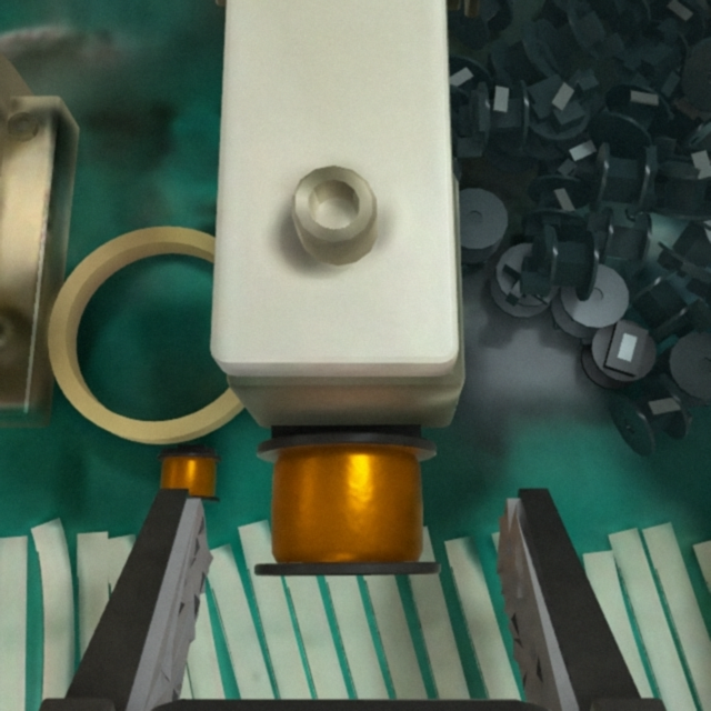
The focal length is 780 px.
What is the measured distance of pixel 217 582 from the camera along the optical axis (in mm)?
341

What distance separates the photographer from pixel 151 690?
0.292 ft

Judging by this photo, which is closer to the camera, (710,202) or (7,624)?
(7,624)

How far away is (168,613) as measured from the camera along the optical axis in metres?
0.097

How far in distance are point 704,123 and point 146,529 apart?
34.8 centimetres

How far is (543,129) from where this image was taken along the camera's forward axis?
353 mm

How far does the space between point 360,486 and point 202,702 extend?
0.228 feet

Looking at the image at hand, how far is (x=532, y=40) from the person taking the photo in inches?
14.85

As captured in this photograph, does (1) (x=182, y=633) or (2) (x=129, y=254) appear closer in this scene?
(1) (x=182, y=633)

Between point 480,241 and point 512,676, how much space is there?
0.191m

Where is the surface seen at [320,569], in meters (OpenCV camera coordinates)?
(-0.005, 0.029, 0.106)

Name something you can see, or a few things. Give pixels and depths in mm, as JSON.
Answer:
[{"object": "beige ring", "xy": [83, 278], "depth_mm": 364}]

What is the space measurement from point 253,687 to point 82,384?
153 millimetres

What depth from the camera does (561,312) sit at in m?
0.369

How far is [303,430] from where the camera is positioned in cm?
12.0

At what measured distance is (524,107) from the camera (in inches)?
13.56

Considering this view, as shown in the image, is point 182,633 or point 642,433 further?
point 642,433

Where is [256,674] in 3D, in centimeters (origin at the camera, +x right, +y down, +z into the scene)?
(-4.2, 13.5, 33.1)
